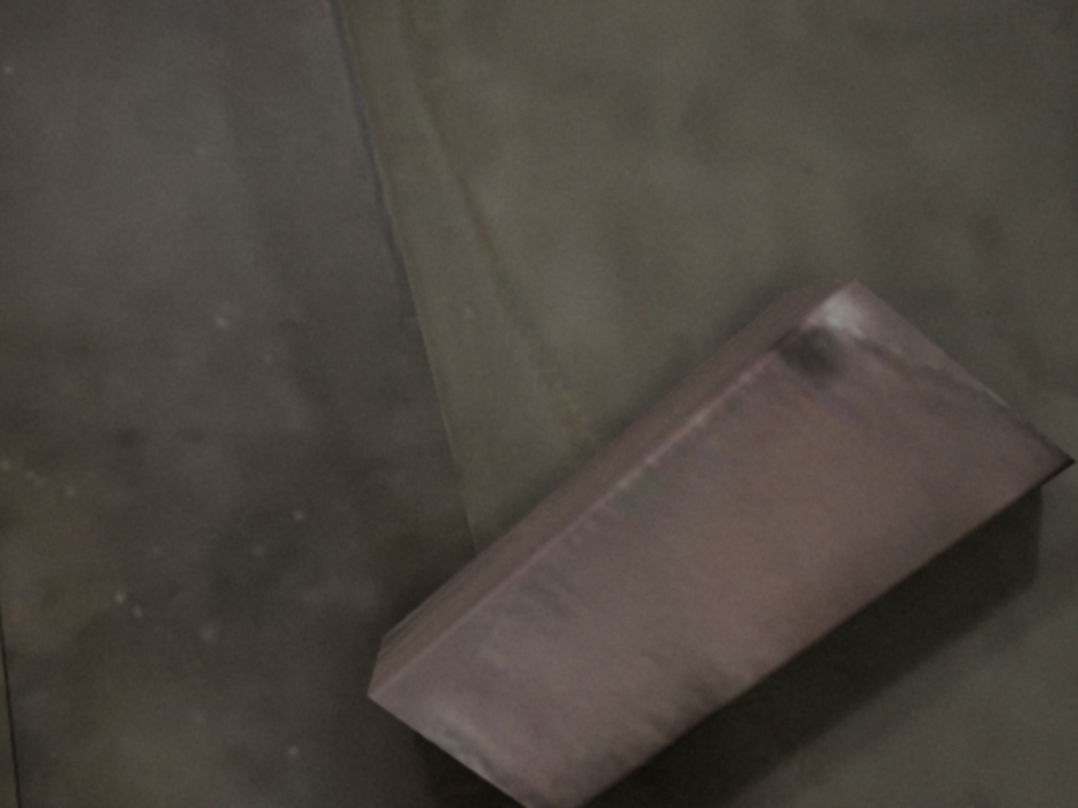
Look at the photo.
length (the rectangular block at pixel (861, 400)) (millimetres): 143
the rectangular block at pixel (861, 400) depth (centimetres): 29
